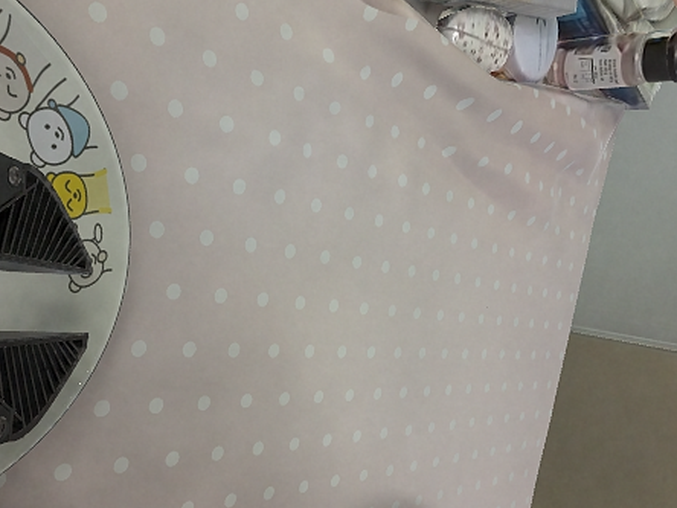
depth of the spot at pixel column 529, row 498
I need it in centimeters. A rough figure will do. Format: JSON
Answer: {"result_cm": 67}
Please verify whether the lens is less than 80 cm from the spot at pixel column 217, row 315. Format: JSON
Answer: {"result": true}
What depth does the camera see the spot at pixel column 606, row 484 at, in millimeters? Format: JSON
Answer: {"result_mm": 1383}
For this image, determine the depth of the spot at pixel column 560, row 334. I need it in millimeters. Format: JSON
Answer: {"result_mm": 672}
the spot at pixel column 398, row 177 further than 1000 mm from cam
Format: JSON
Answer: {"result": false}
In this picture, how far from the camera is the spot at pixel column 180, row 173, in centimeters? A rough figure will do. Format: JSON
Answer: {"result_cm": 33}
